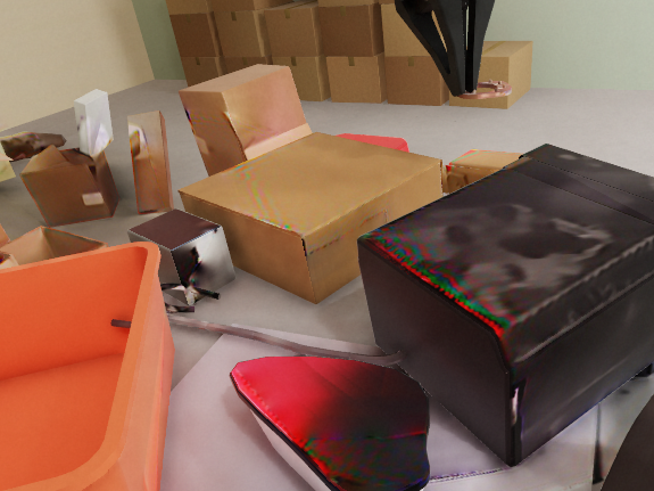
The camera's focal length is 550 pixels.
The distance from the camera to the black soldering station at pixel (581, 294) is 22.2 centimeters.
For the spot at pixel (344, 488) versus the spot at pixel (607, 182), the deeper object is the spot at pixel (607, 182).
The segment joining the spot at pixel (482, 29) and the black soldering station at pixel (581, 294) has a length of 20.7 centimeters.
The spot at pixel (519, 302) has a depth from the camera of 21.8 centimeters.
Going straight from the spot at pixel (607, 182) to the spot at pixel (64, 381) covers 33.2 centimeters.
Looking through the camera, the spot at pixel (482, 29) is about 35.4 centimeters away.
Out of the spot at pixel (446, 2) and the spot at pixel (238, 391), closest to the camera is the spot at pixel (238, 391).
